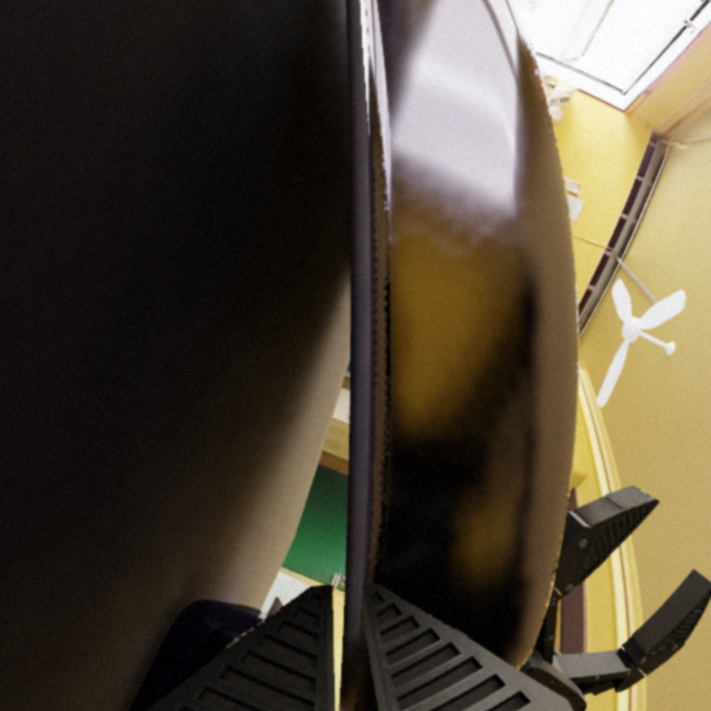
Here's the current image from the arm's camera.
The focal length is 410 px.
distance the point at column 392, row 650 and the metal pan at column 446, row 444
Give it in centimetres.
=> approx 3.8 centimeters
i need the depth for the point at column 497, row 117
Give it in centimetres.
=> Around 7.4 centimeters.
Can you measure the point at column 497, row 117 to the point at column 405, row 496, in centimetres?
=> Just about 7.9 centimeters.
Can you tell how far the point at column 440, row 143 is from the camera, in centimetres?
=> 7.4 centimeters.
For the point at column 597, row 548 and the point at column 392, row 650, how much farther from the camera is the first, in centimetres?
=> Approximately 13.0 centimeters.
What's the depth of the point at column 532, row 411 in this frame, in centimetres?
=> Looks like 7.4 centimeters.
